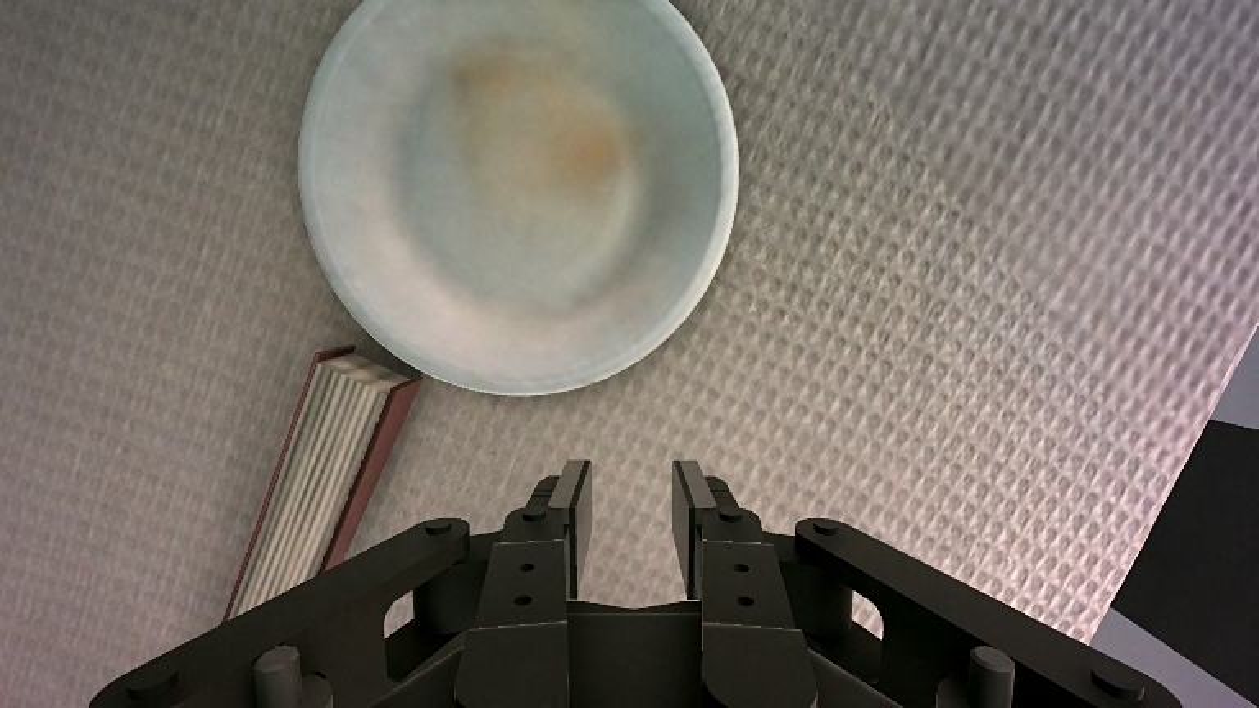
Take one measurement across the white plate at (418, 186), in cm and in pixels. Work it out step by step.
Physical size ≈ 17.1 cm
Edges: (300, 197), (737, 197)
Apparent size = 737 − 300 = 437 px
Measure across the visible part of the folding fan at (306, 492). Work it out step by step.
Physical size ≈ 4.0 cm
Edges: (272, 477), (362, 517)
Apparent size = √((362 − 272)² + (517 − 477)²) = 98 px
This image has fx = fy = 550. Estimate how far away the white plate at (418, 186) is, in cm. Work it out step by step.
Distance = focal length × physical size / apparent size = 550 × 17.1 / 437 = 21.5 cm
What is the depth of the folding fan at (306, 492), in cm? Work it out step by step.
Distance = focal length × physical size / apparent size = 550 × 4.0 / 98 = 22.4 cm
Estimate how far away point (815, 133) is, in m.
0.231
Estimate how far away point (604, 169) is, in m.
0.231
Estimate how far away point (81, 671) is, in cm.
26.5
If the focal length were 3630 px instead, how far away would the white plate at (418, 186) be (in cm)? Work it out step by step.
Distance = focal length × physical size / apparent size = 3630 × 17.1 / 437 = 142.0 cm
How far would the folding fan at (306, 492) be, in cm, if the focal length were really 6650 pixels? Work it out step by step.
Distance = focal length × physical size / apparent size = 6650 × 4.0 / 98 = 271.4 cm
